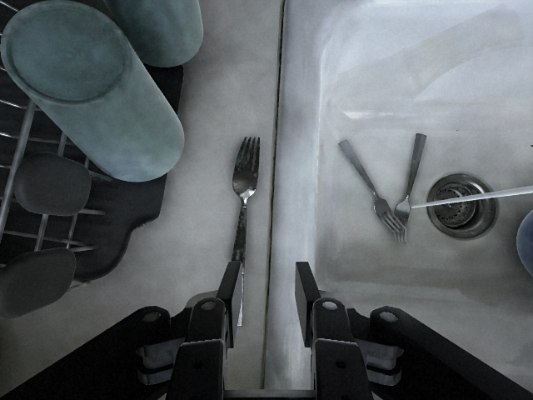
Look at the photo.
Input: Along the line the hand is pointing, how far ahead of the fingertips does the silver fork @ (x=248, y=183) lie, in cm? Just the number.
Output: 12.3
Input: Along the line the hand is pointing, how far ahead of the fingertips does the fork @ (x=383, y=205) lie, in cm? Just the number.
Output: 30.0
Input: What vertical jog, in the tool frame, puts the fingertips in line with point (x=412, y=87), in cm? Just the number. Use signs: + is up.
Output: 17.3
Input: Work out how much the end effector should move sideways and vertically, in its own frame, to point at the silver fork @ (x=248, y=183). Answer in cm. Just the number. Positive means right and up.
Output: [-1.9, 3.8]
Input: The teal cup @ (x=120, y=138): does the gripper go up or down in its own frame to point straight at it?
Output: up
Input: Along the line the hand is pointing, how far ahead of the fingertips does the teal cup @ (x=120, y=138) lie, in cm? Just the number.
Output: 3.7
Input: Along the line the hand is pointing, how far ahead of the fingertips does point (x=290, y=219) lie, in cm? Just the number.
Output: 11.1
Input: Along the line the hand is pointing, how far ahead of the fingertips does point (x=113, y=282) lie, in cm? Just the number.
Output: 12.2
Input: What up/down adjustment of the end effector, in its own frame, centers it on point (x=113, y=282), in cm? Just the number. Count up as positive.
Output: -6.9
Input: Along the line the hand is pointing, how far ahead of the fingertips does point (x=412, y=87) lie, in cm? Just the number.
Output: 30.0
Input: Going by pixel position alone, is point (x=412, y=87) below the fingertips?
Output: no
